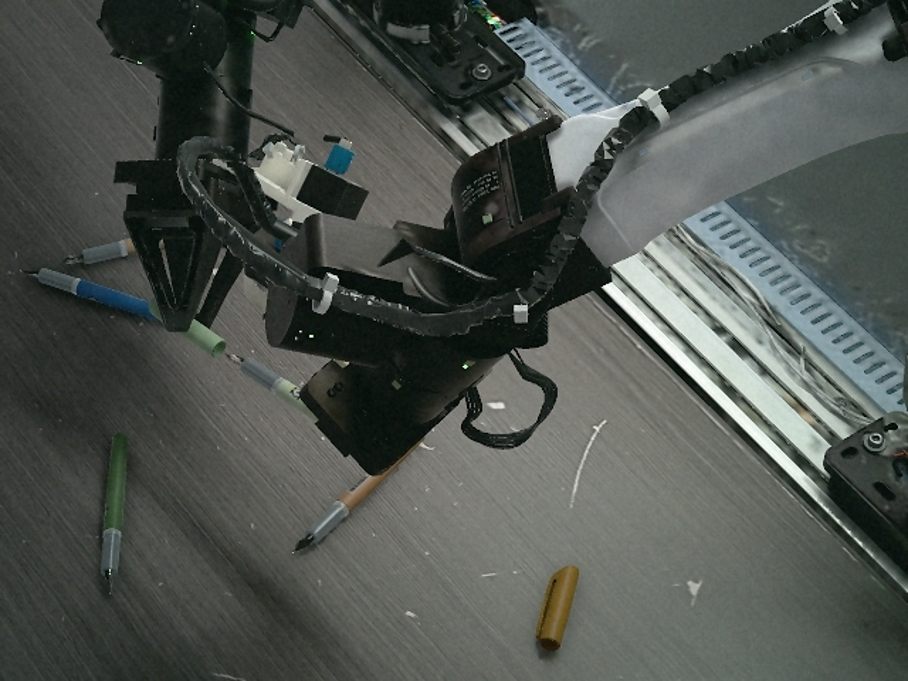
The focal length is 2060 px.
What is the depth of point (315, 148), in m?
1.556
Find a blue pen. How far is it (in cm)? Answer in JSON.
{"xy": [112, 294], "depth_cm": 143.5}
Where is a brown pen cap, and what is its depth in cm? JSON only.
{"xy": [555, 593], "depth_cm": 127.3}
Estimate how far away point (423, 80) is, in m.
1.608
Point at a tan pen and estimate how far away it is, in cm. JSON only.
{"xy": [97, 254], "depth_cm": 146.2}
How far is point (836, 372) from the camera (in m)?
1.415
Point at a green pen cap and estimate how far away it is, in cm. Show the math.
Location: (219, 345)
Edge pixels: (190, 329), (223, 351)
Size in the image = √((223 - 190)² + (351 - 329)²) = 40 px
Actual size ≈ 2.5 cm
Distance from the camera = focal length × actual size / size in the image = 2060 × 2.5 / 40 = 128.8 cm
